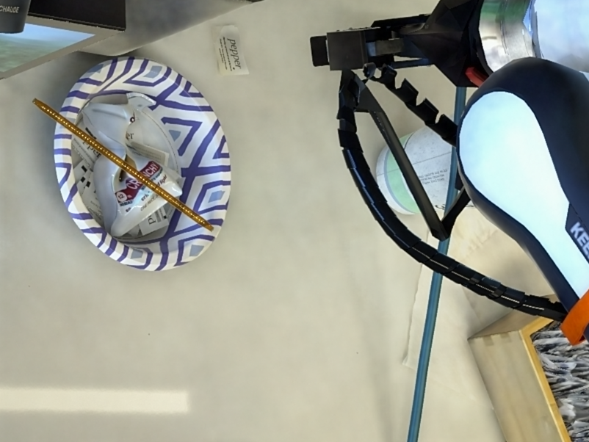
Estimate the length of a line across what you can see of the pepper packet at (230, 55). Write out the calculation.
Physical size ≈ 3.8 cm
Edges: (224, 25), (235, 74)
Size in the image = √((235 - 224)² + (74 - 25)²) = 50 px
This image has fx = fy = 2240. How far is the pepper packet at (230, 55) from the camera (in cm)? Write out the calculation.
Distance from the camera = focal length · physical size / size in the image = 2240 · 3.8 / 50 = 170.2 cm
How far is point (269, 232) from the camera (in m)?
1.68
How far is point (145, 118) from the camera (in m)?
1.62
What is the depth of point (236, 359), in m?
1.63
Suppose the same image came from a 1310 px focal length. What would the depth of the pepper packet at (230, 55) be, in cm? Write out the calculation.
Distance from the camera = focal length · physical size / size in the image = 1310 · 3.8 / 50 = 99.6 cm
